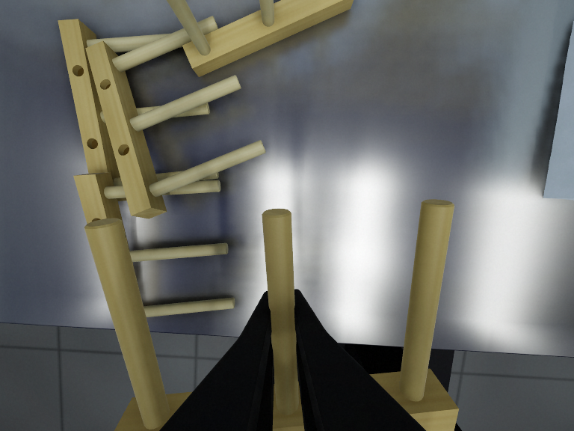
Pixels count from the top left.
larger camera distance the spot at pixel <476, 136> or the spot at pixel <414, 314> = The spot at pixel <476, 136>
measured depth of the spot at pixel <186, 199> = 210 millimeters
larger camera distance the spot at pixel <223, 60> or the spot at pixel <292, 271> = The spot at pixel <223, 60>
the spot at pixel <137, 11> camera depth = 193 millimeters
